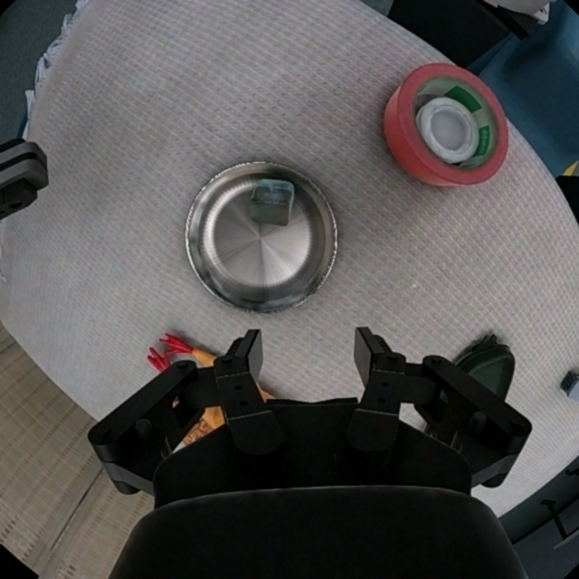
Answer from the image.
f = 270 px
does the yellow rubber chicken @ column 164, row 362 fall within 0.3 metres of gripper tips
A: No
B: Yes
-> B
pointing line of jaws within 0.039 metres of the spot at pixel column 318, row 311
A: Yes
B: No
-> A
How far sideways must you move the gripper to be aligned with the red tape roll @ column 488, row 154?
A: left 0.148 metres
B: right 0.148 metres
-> B
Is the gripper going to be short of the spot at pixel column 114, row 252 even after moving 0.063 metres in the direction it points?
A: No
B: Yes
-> B
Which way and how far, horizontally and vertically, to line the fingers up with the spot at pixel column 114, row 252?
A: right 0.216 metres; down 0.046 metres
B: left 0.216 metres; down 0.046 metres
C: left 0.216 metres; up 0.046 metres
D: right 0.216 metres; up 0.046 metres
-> C
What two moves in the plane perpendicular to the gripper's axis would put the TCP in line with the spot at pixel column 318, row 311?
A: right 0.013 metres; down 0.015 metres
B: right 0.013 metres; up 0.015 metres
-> A
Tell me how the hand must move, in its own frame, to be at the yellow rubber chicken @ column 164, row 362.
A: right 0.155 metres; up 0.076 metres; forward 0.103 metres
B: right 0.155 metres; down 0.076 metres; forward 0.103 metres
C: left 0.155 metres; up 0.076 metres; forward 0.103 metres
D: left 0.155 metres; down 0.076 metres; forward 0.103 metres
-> D
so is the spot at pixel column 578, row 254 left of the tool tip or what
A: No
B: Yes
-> A
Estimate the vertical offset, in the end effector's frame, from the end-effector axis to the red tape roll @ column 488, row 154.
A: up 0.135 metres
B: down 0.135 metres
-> A
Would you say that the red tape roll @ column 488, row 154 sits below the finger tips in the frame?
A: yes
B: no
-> B
